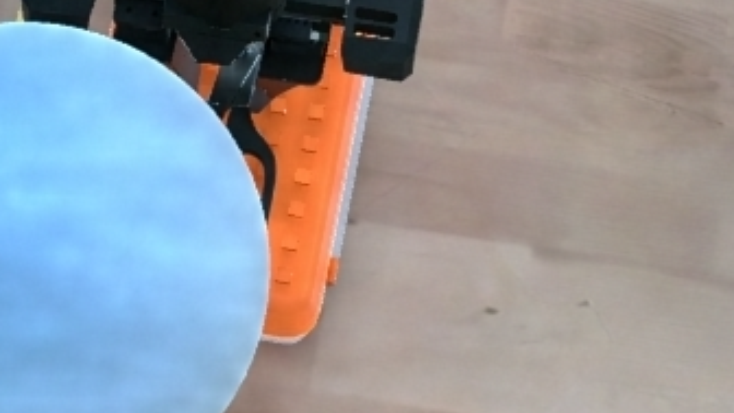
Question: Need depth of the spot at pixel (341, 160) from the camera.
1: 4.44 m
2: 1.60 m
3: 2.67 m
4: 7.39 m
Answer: 2

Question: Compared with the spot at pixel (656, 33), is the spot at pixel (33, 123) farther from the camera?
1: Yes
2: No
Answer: 2

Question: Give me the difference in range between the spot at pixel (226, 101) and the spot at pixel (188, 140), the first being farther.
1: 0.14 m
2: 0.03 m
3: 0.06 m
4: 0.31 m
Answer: 4

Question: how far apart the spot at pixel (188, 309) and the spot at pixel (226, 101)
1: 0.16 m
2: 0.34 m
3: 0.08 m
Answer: 2

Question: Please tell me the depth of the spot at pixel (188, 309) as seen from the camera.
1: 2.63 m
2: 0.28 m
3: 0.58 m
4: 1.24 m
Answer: 4

